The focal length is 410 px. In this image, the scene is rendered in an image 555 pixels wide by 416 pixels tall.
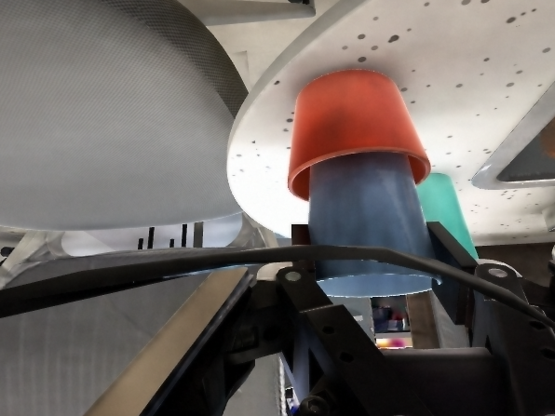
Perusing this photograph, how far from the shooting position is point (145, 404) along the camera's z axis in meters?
0.08

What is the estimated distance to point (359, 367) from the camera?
0.276ft

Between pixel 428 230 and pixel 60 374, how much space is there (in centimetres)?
61.8

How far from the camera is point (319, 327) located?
9.5cm

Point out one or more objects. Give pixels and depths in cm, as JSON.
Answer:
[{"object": "chair", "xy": [83, 65], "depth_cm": 28.6}]

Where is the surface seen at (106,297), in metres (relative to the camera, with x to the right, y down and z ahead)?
(-0.264, 0.133, 0.646)

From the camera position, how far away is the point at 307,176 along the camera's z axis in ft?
0.62

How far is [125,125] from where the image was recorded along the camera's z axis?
35.2 cm

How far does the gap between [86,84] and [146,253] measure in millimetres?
405

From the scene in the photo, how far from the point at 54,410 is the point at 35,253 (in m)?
0.24

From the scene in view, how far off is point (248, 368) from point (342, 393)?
0.05 metres

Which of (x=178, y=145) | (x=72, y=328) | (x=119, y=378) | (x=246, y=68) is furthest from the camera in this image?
(x=246, y=68)

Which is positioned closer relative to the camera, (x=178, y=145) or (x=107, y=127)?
(x=107, y=127)

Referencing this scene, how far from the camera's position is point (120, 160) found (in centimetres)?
41.8

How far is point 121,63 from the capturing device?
286 mm

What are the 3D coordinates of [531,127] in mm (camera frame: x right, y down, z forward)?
(131, -43, 211)

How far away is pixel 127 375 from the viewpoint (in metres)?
0.08

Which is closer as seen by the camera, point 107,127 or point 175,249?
point 107,127
